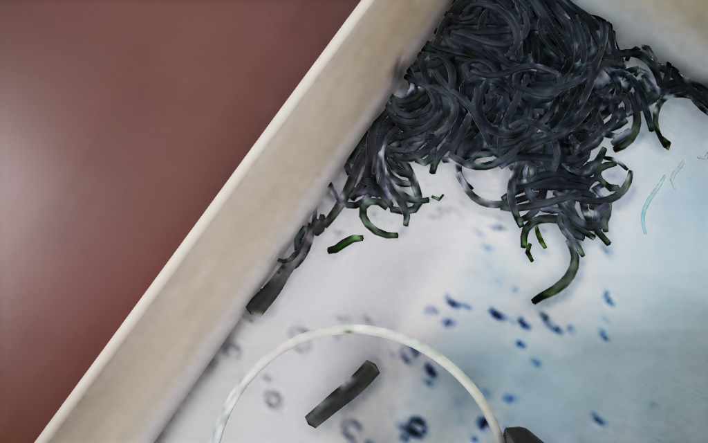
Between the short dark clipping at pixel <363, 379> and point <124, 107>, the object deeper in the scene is point <124, 107>.
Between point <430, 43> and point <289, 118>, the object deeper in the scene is point <430, 43>.
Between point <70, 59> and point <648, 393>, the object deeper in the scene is point <70, 59>.
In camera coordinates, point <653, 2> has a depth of 166 millimeters.
